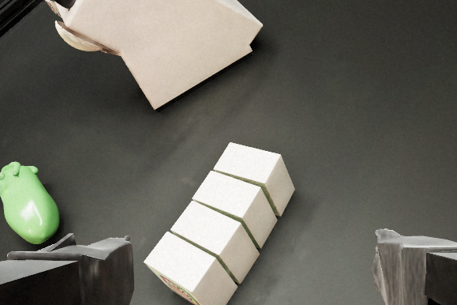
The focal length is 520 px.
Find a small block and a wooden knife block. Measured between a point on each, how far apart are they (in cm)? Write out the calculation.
Small block: at (201, 280), depth ≈ 26.5 cm
Wooden knife block: at (166, 15), depth ≈ 36.6 cm
Offset in the image plane ≈ 16.1 cm
Depth offset = 36.6 − 26.5 = 10.1 cm
Straight-line distance = √(offset in the image plane² + depth offset²) = √(16.1² + 10.1²) = 19.0 cm
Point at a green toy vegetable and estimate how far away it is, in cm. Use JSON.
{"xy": [25, 195], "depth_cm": 35.4}
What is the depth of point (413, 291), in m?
0.095
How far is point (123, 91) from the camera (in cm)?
44.7
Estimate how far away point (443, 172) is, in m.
0.303
